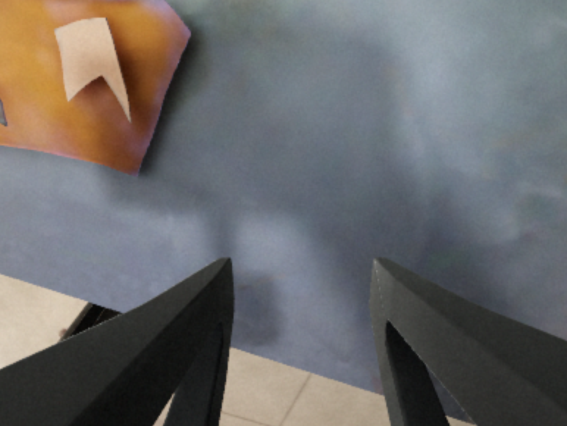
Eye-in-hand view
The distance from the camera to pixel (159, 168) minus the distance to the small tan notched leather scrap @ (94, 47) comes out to 2.8 cm.
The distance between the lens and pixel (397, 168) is 16.6 cm.
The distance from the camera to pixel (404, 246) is 18.4 cm.
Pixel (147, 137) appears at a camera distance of 16.0 cm.
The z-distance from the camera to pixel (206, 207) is 17.8 cm.
